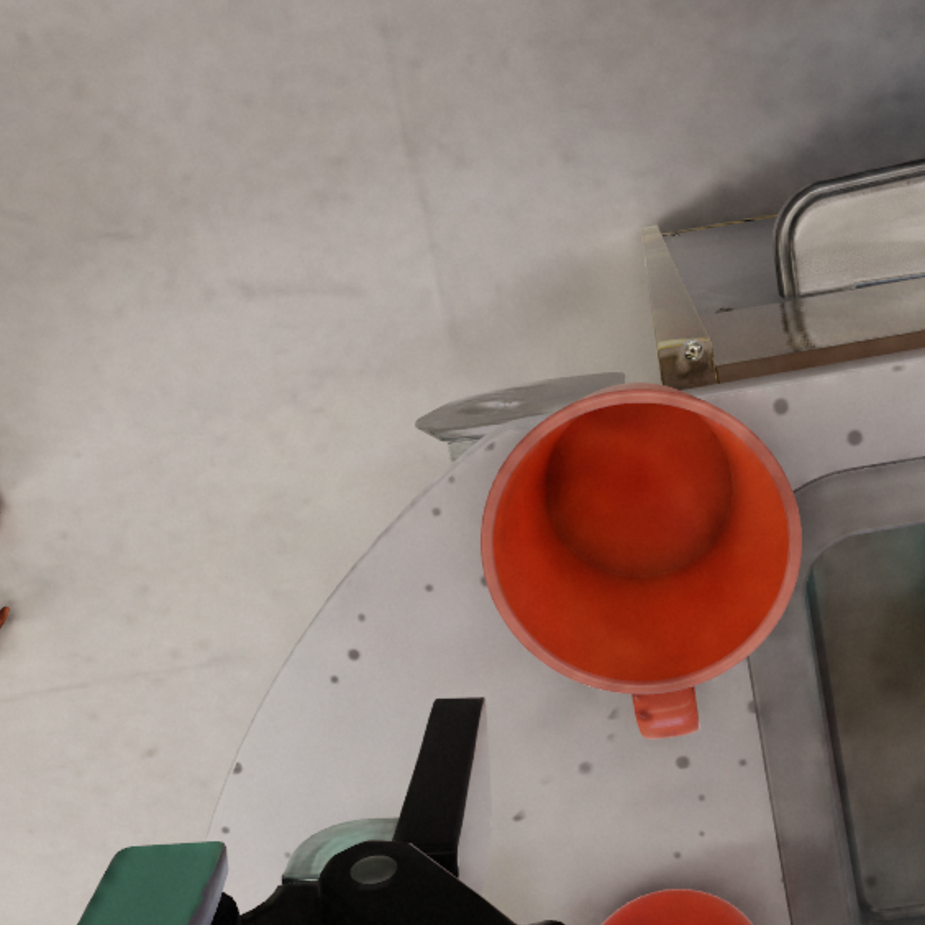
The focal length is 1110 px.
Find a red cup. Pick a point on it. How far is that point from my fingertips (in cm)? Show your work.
Where the fingertips would meet: at (773, 699), depth ≈ 16.8 cm
Red cup: at (642, 505), depth ≈ 24.0 cm
Ahead = object depth − fingertip depth = 24.0 − 16.8 = 7.2 cm
Right of the fingertips ≈ -1.7 cm
Down from the fingertips ≈ -2.6 cm
Straight-line distance = √(ahead² + right² + down²) = √(7.2² + (-1.7)² + (-2.6)²) = 7.8 cm
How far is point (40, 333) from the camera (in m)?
0.809
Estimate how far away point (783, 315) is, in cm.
30.3
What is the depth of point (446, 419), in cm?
38.0
